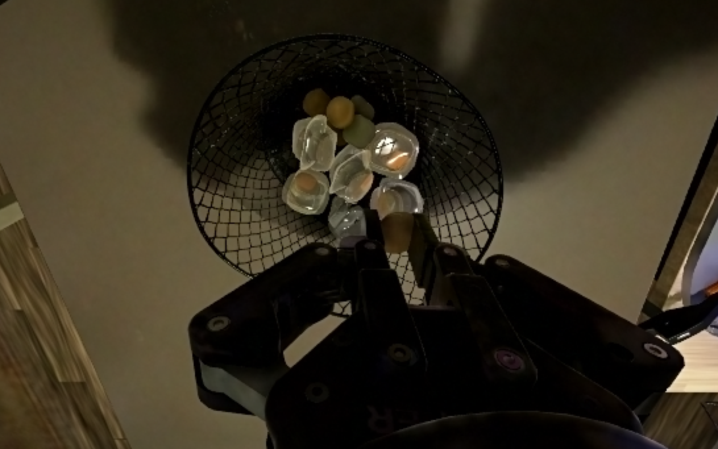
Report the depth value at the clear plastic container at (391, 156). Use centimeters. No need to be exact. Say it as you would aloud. twenty-seven centimetres
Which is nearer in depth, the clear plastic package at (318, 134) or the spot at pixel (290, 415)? the spot at pixel (290, 415)
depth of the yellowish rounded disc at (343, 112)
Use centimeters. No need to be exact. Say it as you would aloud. twenty-seven centimetres
